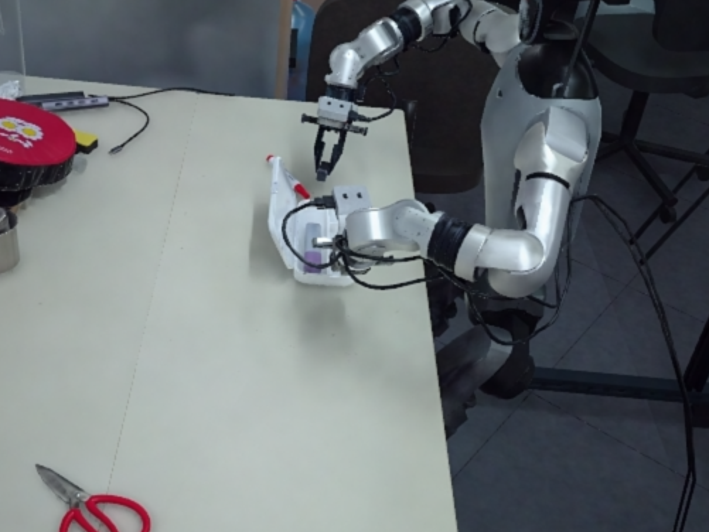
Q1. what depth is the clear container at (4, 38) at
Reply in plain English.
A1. It's 1.72 m away.

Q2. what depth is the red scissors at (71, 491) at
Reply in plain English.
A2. It's 1.11 m away.

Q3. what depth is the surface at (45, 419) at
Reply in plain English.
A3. It's 1.20 m away.

